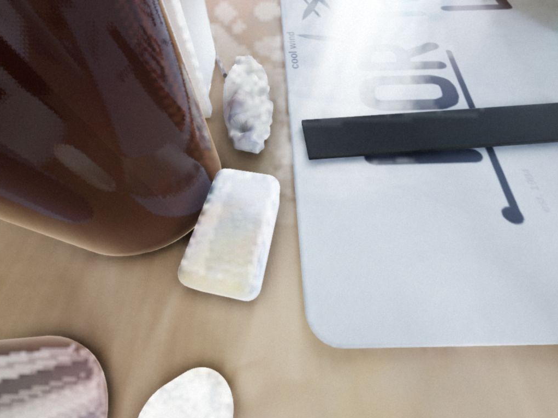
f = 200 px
The black strap located at [483, 122] lies at roughly 10.8 centimeters from the camera.
The small white block located at [249, 202] has a width of 2.6 centimeters.
The overall length of the small white block located at [249, 202] works out to 4.4 centimeters.
The range from the camera to the small white block located at [249, 202] is 7.1 centimeters.
